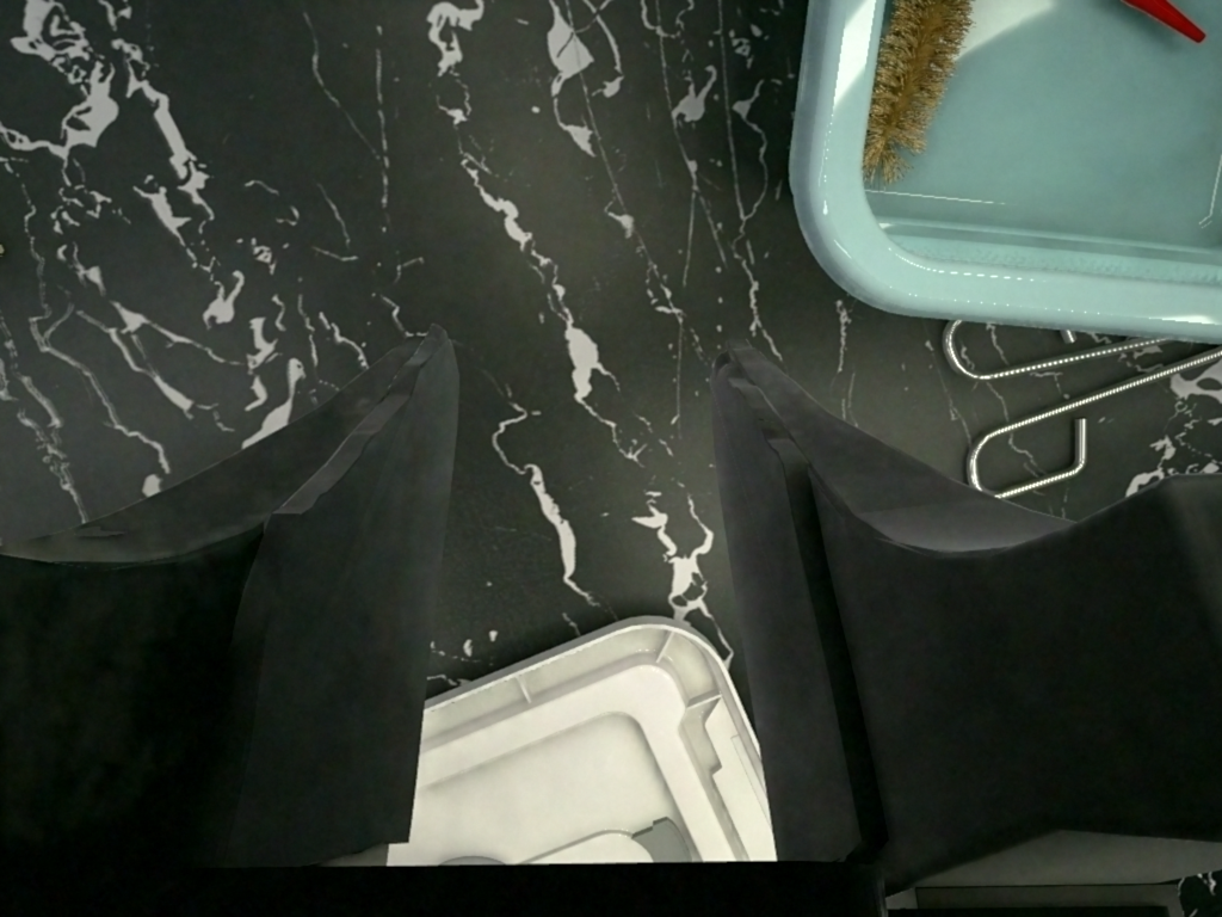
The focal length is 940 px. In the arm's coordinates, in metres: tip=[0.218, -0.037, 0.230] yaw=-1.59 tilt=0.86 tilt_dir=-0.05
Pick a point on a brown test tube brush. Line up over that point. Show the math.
Brown test tube brush: at (936, 19)
Where the gripper would land: (584, 269)
Gap right in the image: about 0.120 m
Gap up in the image: about 0.078 m
Image right, in the arm's axes = (cos(yaw), sin(yaw)) = (cos(-1.59), sin(-1.59)) = (-0.019, -1.000)
Image up, in the arm's axes = (-sin(yaw), cos(yaw)) = (1.000, -0.019)
Move = gap right * image right + gap up * image up = 0.120 * (-0.019, -1.000) + 0.078 * (1.000, -0.019) = (0.076, -0.121) m
New position = tip + move = (0.218, -0.037) + (0.076, -0.121) = (0.294, -0.158) m
Distance to move = sqrt(0.076^2 + (-0.121)^2) = 0.143 m
Lined up already (within 0.02 m)? 0.143 >= 0.02, so no
